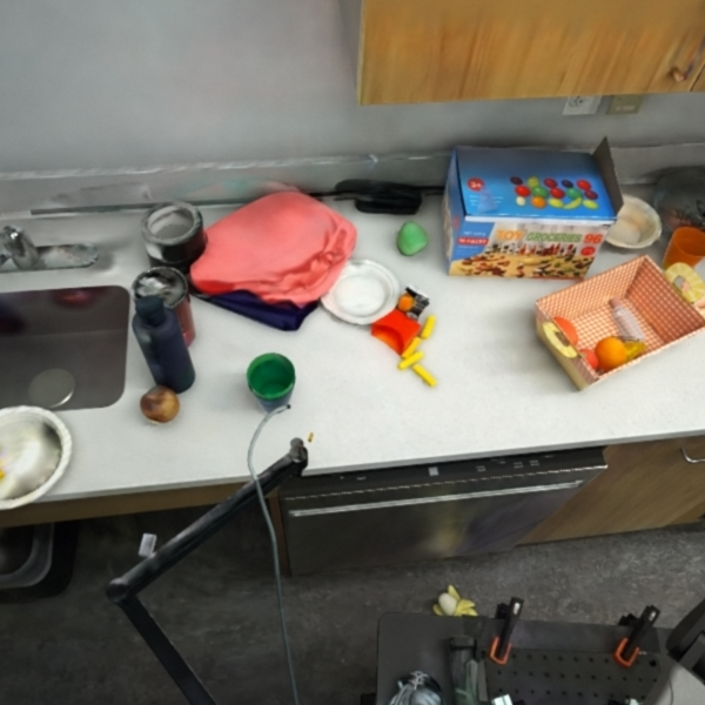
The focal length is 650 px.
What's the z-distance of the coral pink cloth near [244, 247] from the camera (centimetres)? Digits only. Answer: 127
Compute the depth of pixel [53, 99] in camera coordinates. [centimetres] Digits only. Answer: 115
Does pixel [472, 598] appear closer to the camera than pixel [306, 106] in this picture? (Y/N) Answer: N.
